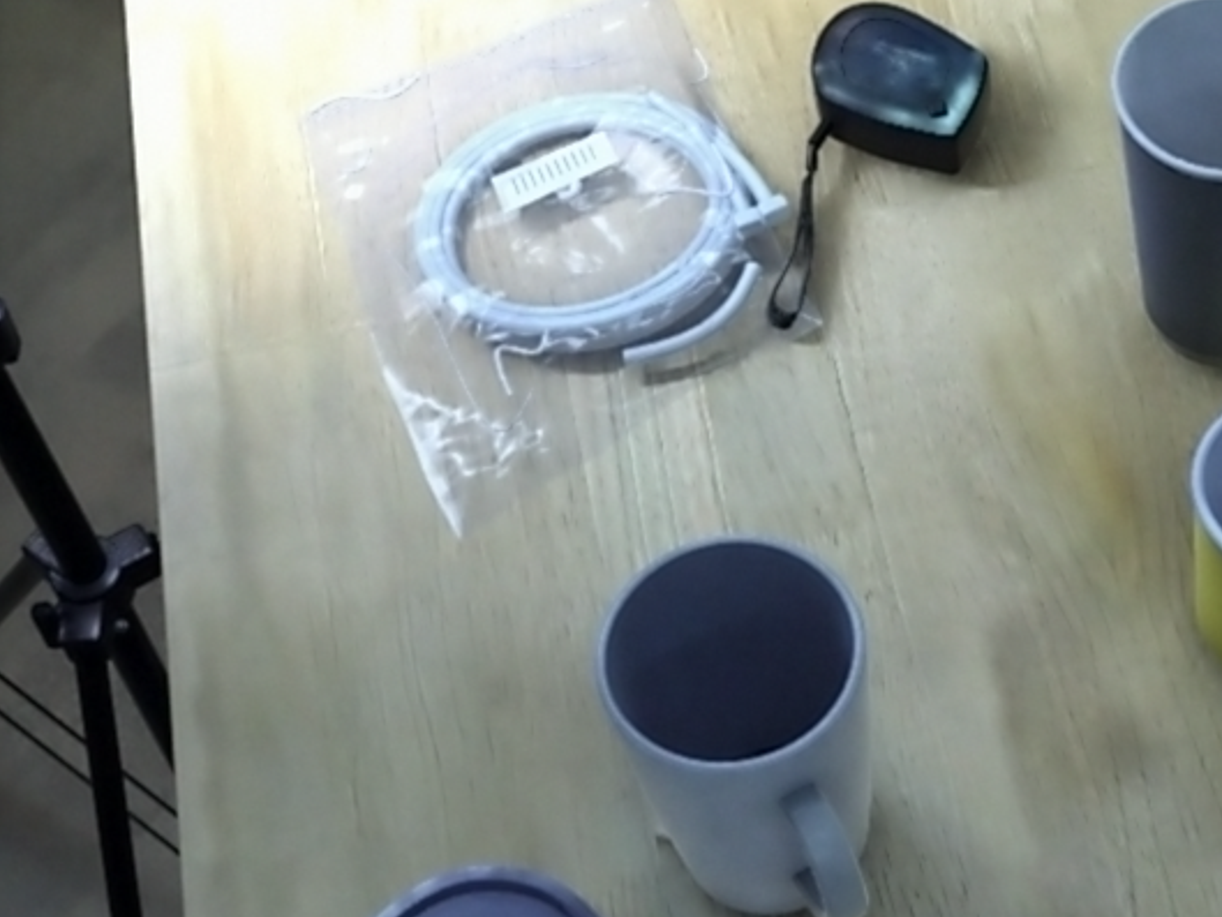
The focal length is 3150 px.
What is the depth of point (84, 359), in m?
2.107
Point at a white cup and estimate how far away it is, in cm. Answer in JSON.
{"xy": [687, 664], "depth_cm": 105.5}
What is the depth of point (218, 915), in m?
1.087
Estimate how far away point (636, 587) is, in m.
1.008
